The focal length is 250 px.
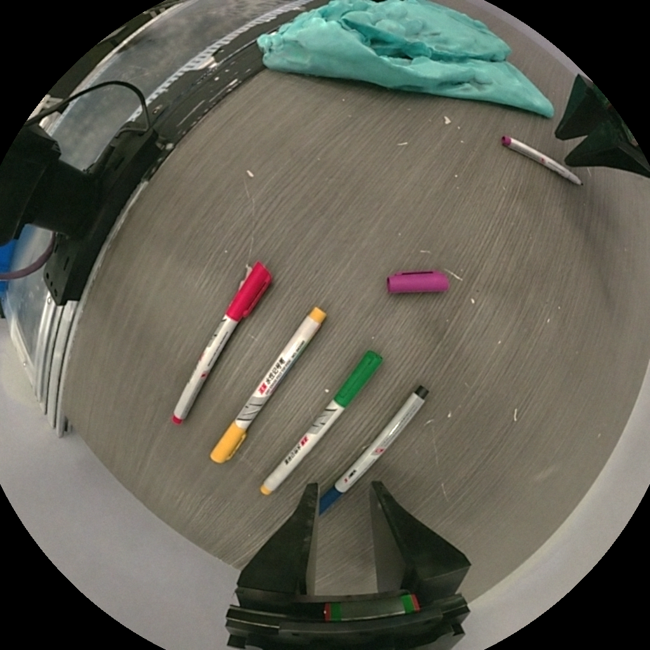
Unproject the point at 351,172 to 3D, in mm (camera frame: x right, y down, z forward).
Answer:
(20, -114, 161)

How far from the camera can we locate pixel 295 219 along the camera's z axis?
164 mm

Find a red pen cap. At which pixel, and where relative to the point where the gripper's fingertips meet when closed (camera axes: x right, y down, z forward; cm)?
(237,310), offset (-6.9, -11.5, 3.1)

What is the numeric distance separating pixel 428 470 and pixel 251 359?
0.166 metres

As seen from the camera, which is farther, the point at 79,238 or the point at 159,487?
the point at 159,487

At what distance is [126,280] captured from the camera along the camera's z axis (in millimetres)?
170

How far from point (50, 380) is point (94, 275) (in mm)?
184

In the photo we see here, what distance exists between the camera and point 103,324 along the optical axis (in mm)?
172

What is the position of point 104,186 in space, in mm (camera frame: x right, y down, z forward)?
(-205, -129, 141)

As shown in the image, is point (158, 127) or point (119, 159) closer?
point (119, 159)

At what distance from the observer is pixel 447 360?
16.4cm

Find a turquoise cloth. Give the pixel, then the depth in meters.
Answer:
(436, 65), 0.124 meters

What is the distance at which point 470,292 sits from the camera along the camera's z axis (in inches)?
6.38

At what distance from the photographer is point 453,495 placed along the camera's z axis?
0.168 meters

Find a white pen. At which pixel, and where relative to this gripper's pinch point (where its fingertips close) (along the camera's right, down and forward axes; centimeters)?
(407, 407), offset (4.5, -5.0, 3.2)

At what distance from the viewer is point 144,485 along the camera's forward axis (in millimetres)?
178

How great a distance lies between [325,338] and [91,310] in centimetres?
23.7

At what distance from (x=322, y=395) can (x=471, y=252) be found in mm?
153

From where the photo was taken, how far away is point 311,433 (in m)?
0.159

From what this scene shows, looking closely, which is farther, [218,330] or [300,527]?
[218,330]

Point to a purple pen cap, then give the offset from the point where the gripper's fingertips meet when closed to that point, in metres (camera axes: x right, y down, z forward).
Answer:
[409, 281], offset (0.042, -0.133, 0.026)
